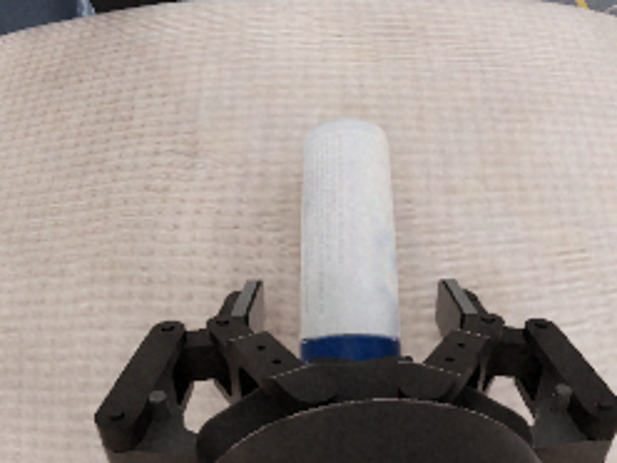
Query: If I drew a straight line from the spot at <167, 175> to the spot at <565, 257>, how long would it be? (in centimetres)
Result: approximately 23.1 centimetres
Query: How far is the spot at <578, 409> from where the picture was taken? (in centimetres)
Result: approximately 10.2 centimetres
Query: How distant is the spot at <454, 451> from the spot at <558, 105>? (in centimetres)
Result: approximately 28.1 centimetres
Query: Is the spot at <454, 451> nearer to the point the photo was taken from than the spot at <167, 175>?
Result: yes
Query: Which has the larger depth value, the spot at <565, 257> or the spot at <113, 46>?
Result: the spot at <113, 46>
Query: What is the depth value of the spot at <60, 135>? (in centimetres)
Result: approximately 27.4 centimetres
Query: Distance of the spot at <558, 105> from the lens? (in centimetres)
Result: approximately 27.1 centimetres
